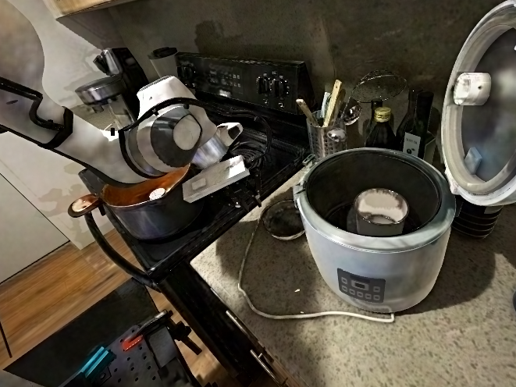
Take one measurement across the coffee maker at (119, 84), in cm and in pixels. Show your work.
Real size: about 30.3 cm
Opposite edges: (91, 107), (141, 68)
Size in the image = sqrt((141 - 91)^2 + (107 - 68)^2) = 63 px
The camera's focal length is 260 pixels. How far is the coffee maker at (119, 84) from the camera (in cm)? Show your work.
Depth = focal length * real size / size in the image = 260 * 30.3 / 63 = 125.0 cm
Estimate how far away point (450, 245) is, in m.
0.58
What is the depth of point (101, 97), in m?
1.19
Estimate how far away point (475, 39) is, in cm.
37.3
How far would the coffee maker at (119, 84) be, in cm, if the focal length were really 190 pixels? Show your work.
Depth = focal length * real size / size in the image = 190 * 30.3 / 63 = 91.4 cm
